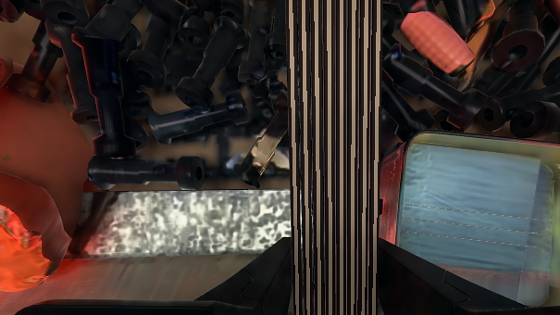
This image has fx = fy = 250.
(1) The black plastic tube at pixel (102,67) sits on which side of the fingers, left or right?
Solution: Left, I think.
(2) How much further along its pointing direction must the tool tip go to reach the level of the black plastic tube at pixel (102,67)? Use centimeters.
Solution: The black plastic tube at pixel (102,67) is 7.4 cm ahead.
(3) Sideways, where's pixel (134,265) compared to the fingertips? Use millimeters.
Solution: Should be 133 mm to the left.
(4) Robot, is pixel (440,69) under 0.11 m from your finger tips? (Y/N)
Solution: N
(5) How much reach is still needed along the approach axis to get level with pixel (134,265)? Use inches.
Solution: That'd be 2.5 in.
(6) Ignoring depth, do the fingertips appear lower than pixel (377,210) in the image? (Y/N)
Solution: Y.
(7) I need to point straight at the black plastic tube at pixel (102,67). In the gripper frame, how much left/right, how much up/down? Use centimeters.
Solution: The alignment correction needed for the black plastic tube at pixel (102,67) in the gripper frame is 13.3 cm to the left and 8.1 cm up.
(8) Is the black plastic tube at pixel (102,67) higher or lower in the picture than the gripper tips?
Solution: In the picture, the black plastic tube at pixel (102,67) appears higher than the gripper tips.
